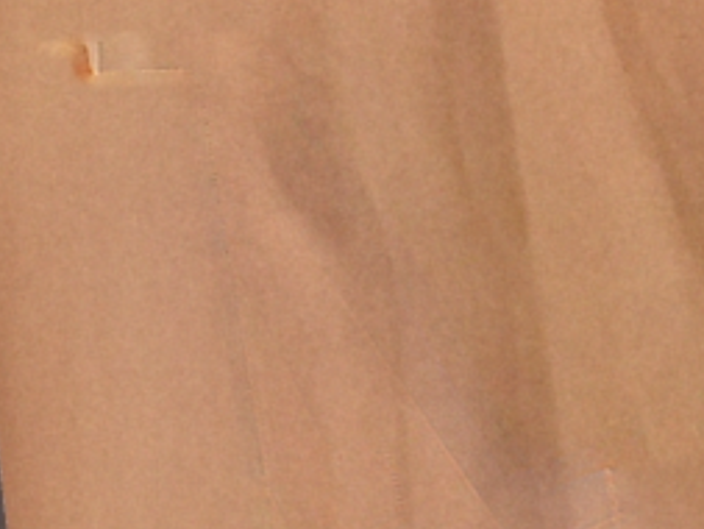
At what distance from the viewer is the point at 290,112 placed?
6.678 feet

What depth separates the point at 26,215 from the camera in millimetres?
1999

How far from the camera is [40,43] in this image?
6.700 feet

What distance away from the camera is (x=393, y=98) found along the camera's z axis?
6.705ft

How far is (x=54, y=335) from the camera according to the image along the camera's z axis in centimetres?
197.1

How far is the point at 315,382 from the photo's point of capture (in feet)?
6.465

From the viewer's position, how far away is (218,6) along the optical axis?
6.756ft

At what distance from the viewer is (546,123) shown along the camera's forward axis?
2044mm

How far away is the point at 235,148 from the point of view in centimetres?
202.4
